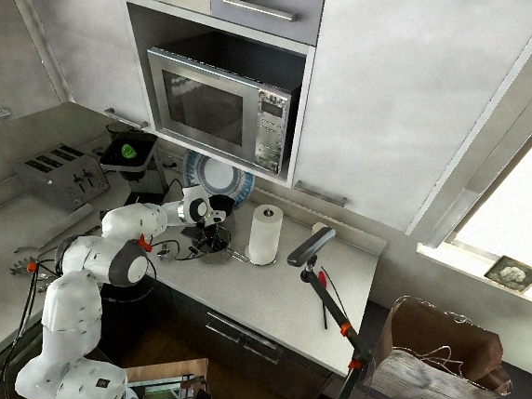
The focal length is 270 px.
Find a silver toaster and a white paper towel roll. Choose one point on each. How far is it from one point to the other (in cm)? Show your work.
Silver toaster: pixel (57, 179), depth: about 122.1 cm
White paper towel roll: pixel (267, 243), depth: about 117.3 cm
Offset across the image: about 98.8 cm
Depth offset = 122.1 - 117.3 = 4.8 cm
Total distance = sqrt(offset across the image^2 + depth offset^2) = sqrt(98.8^2 + 4.8^2) = 98.9 cm
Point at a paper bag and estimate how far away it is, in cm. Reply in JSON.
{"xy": [431, 342], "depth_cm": 132.6}
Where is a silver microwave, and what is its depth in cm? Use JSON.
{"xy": [195, 79], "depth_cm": 82.4}
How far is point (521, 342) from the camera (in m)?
1.463
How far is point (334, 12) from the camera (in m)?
0.580
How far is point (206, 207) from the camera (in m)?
1.099
